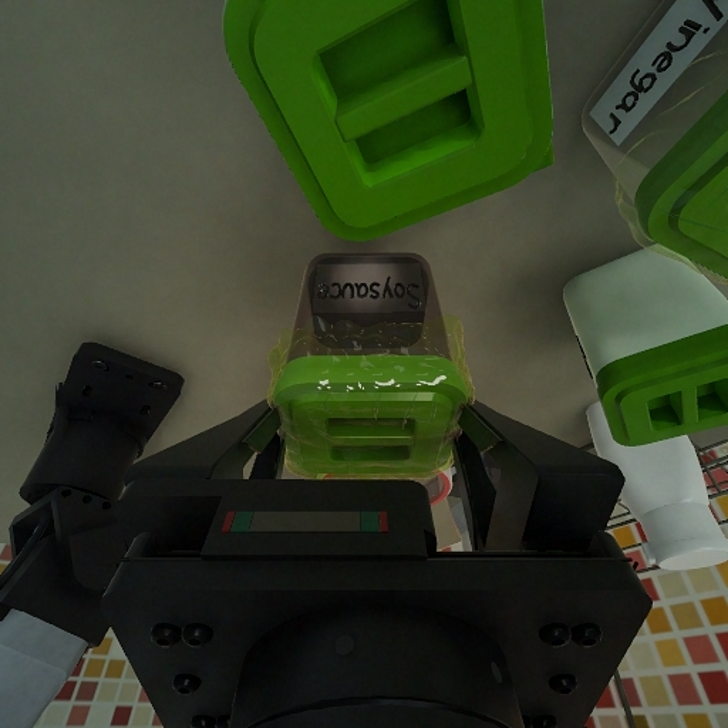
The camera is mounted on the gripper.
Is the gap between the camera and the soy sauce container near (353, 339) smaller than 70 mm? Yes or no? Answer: No
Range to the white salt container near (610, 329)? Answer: Roughly 216 mm
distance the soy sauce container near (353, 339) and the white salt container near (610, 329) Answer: Roughly 144 mm
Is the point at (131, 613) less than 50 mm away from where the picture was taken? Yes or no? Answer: No
